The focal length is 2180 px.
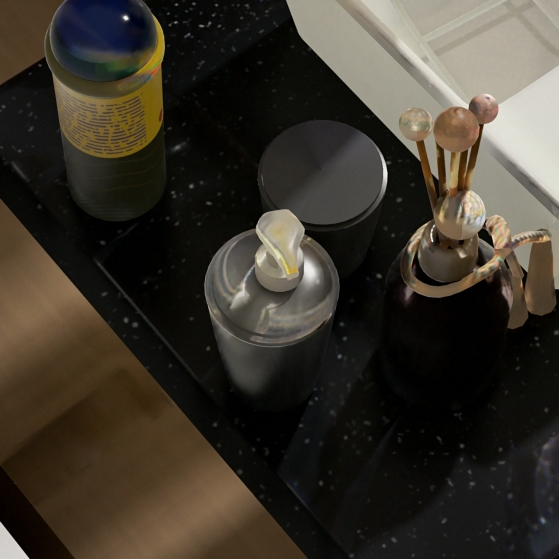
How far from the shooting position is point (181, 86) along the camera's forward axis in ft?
4.93

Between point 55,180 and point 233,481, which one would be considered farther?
point 233,481

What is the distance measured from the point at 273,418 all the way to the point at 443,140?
0.29 meters

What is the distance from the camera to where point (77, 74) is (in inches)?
51.24

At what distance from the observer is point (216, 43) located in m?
1.52

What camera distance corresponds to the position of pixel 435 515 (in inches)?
53.31

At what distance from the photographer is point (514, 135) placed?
52.20 inches

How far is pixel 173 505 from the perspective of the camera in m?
2.22

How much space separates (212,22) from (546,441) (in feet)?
1.27

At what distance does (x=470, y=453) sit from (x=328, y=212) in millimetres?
178

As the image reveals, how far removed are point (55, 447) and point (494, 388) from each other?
36.77 inches

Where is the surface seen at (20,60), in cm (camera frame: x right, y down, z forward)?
(-29.4, -24.8, 247.3)

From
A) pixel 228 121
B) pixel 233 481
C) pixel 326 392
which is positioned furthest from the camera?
pixel 233 481

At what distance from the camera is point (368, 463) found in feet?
4.50

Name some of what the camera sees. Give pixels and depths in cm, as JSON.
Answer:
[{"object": "reed diffuser bottle", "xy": [457, 274], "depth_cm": 127.2}, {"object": "grey soap dispenser", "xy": [272, 324], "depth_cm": 127.5}]

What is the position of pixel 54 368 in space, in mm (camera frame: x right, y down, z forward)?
(-237, 94, 2289)

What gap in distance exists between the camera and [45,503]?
2217 millimetres

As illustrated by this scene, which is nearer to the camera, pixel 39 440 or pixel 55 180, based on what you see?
pixel 55 180
